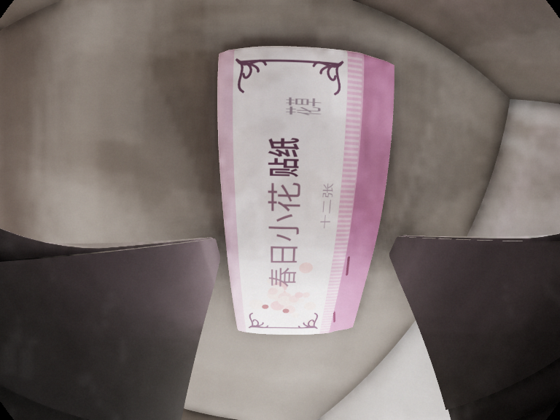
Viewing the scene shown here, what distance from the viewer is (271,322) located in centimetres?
11.1

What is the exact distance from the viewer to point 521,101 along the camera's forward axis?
0.063 meters

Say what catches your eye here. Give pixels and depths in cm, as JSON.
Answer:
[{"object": "pink white packet", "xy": [337, 125], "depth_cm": 7.6}]

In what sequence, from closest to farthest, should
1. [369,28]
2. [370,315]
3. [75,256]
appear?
[75,256] → [369,28] → [370,315]

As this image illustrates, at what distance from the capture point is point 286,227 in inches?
3.52

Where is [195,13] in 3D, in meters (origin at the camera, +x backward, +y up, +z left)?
(-0.063, 0.075, 0.033)

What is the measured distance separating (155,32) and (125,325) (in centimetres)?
9.9

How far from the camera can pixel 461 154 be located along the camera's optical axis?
0.084 meters

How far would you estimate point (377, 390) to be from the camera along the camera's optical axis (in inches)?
5.09

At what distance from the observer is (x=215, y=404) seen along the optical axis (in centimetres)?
17.1

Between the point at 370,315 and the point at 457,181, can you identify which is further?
the point at 370,315

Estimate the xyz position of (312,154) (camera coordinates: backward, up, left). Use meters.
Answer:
(-0.080, 0.019, -0.011)

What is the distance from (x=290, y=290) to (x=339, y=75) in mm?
90

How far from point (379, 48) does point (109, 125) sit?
11.5cm

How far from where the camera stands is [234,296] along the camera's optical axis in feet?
0.342

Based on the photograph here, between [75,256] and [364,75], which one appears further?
[364,75]

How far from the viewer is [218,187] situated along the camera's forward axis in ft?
0.294

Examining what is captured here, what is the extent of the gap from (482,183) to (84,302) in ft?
0.496
